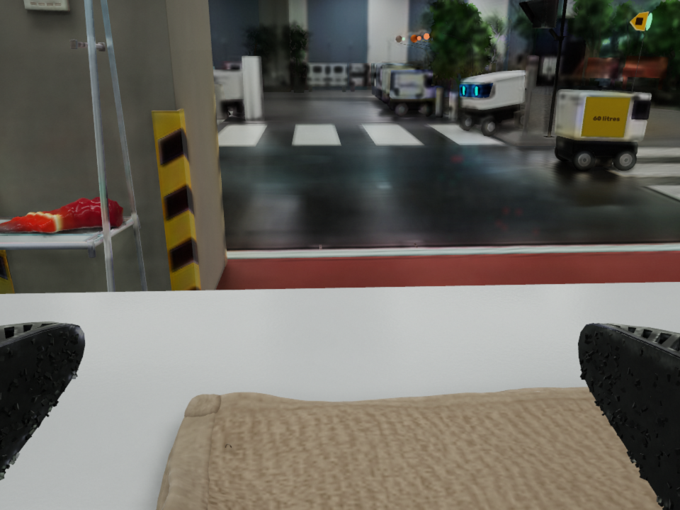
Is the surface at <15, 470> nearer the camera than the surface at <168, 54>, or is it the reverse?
the surface at <15, 470>
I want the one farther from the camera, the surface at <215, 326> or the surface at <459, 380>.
the surface at <215, 326>
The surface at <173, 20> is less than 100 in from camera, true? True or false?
true
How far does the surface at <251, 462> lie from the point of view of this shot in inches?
10.7 in
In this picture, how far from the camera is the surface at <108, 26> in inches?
66.0 in
